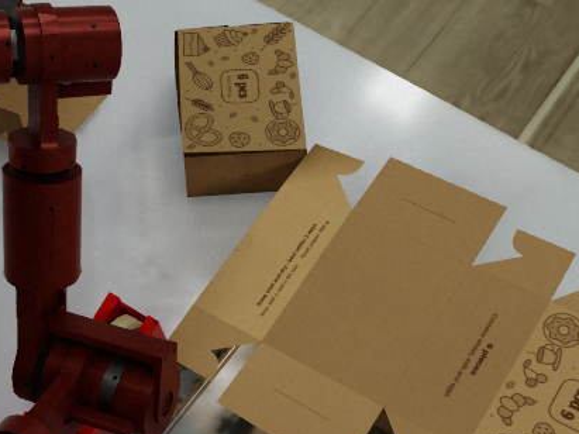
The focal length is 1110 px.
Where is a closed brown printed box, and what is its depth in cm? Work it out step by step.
Position in the image: (257, 66)
Endpoints: (233, 26), (248, 192)
Size in the image = sqrt((248 - 233)^2 + (192 - 26)^2) = 167 px
True size ≈ 17.8 cm
Depth = focal length * true size / size in the image = 1110 * 17.8 / 167 = 118.3 cm
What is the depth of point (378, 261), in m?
1.027
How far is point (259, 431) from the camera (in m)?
1.040
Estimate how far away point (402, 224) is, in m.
1.045
